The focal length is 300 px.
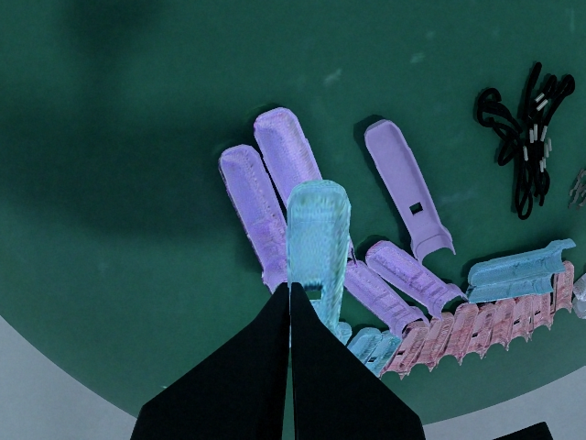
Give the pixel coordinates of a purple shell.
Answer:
[389, 147]

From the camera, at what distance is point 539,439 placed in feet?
0.09

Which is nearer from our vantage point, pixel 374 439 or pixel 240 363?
pixel 374 439

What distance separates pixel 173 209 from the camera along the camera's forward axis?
0.499 ft

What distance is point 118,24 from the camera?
0.09m

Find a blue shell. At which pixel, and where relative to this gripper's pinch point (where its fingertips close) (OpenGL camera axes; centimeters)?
[508, 269], offset (15.2, -0.6, -6.2)

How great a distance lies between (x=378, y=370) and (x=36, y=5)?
348 millimetres

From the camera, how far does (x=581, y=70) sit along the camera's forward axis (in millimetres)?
93

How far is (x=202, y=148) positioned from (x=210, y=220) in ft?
0.13

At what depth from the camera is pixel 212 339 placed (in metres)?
0.23

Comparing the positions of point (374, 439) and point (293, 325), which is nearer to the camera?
point (374, 439)

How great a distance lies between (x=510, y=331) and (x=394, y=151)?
224 millimetres

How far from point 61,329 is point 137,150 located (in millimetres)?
262

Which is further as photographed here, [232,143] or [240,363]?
[232,143]

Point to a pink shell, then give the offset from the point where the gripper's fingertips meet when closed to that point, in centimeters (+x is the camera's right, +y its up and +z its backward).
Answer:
(471, 313), offset (14.0, -4.5, -9.0)

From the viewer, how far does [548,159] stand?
0.418ft

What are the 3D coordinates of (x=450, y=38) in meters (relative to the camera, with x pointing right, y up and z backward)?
(0.064, 0.074, -0.098)

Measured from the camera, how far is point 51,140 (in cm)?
12.5

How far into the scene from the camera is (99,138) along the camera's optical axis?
126 mm

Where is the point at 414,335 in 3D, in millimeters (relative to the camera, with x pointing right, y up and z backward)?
(99, -93, -222)
